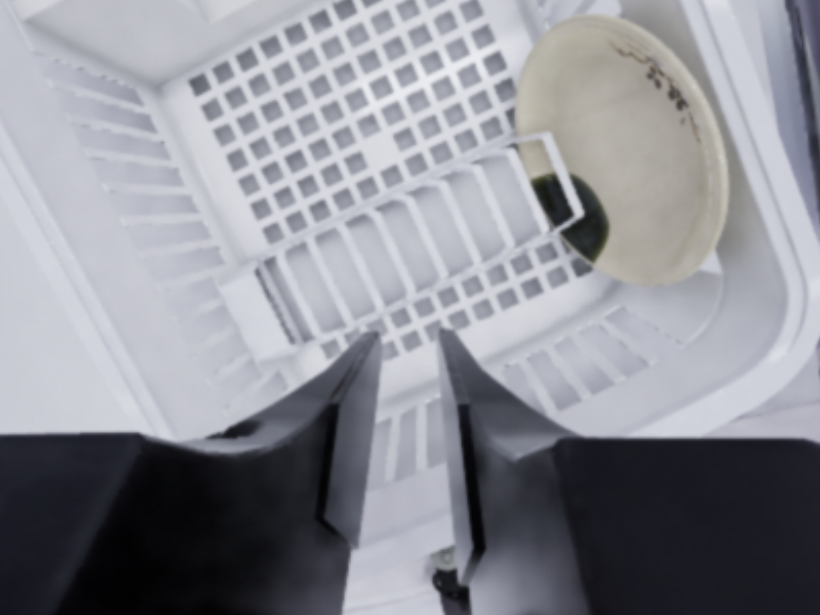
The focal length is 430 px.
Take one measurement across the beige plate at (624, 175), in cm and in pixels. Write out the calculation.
Real size ≈ 14.3 cm
Edges: (569, 18), (681, 280)
Apparent size = √((681 − 569)² + (280 − 18)²) = 285 px
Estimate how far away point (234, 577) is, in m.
0.048
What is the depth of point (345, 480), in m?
0.095
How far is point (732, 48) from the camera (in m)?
0.174
